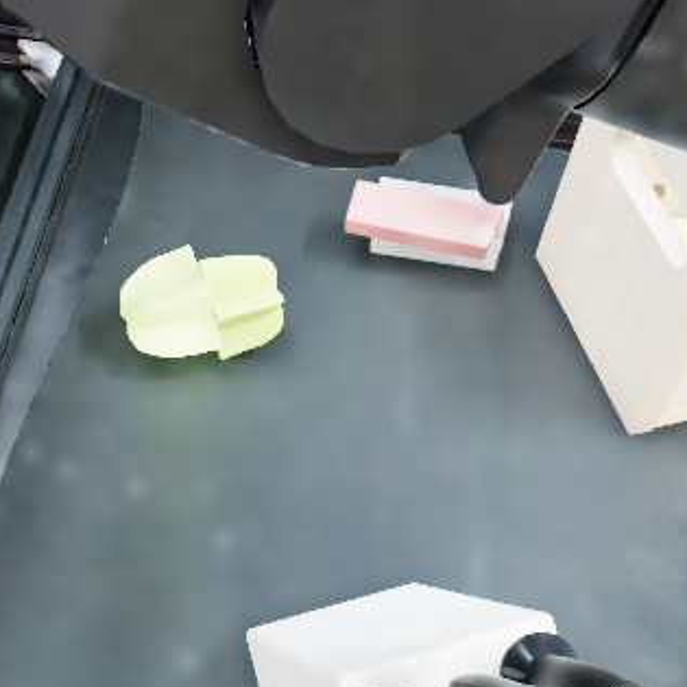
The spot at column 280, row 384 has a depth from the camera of 56 cm.
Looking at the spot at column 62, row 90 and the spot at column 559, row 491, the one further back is the spot at column 62, row 90.
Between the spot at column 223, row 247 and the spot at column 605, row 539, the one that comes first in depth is the spot at column 605, row 539.
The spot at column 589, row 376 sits 58 cm from the camera.
